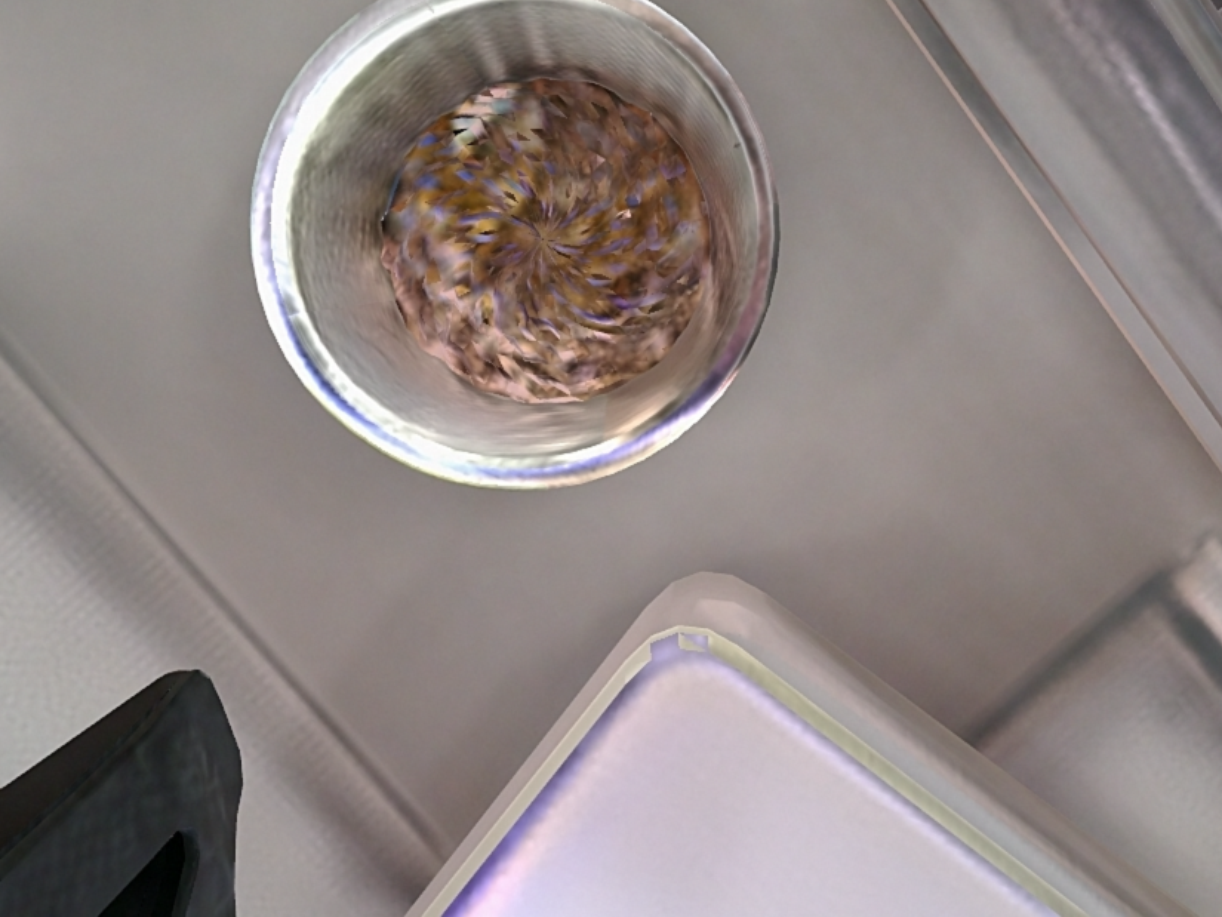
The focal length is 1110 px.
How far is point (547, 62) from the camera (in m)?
0.197
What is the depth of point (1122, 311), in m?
0.209
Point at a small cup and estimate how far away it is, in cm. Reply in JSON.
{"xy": [396, 98], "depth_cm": 18.8}
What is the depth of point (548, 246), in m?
0.200
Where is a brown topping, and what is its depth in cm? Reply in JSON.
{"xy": [557, 194], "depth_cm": 20.0}
